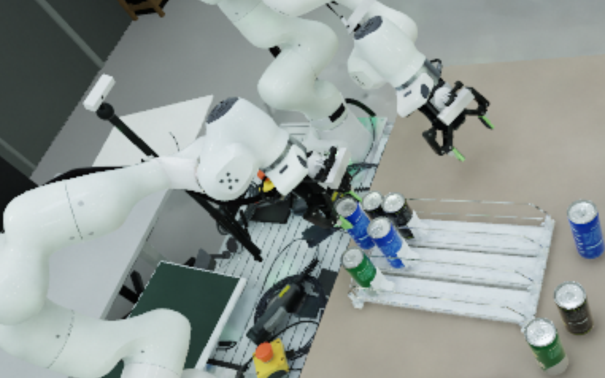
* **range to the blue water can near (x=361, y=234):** 1.32 m
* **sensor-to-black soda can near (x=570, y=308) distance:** 1.04 m
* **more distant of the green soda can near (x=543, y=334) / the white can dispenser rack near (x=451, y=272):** the white can dispenser rack
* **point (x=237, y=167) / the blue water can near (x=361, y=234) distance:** 0.33 m
